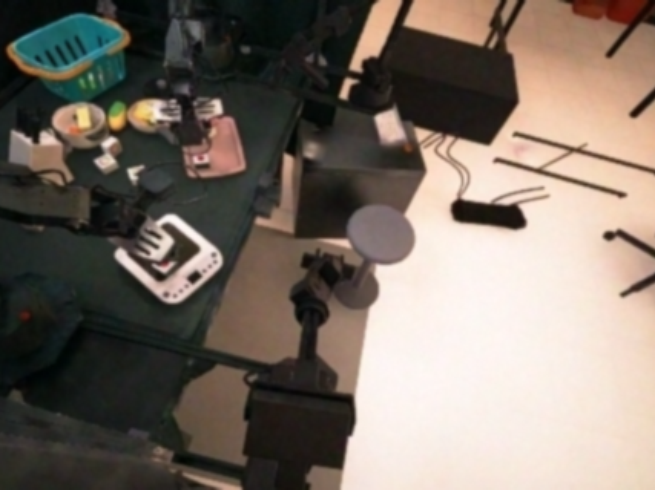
need distance the surface at (293, 405) to the pot at (66, 117)
Answer in a sentence.
The pot at (66, 117) lies at a distance from the surface at (293, 405) of about 1.008 m.

Guess how far the pot at (66, 117) is from the lens. Answer in a sentence.
In camera coordinates, the pot at (66, 117) has a depth of 0.940 m.

Judging by depth only, is the surface at (200, 270) nearer to the viewer than the surface at (293, 405)?
no

What is the distance between the surface at (381, 109) and the surface at (229, 331), measured point to point? Answer in a sentence.
The real-world distance between the surface at (381, 109) and the surface at (229, 331) is approximately 1.034 m.

Report the depth value at the surface at (287, 388). Answer in a sentence.
From the lens, the surface at (287, 388) is about 0.354 m away.

How far off is the surface at (381, 109) from whoever took this picture? Answer in a sentence.
Along the camera's viewing axis, the surface at (381, 109) is 1.153 m out.

Need the closer of the surface at (129, 210) and the surface at (74, 46) to the camera. Answer in a sentence.
Between the surface at (129, 210) and the surface at (74, 46), the one more in the foreground is the surface at (129, 210).

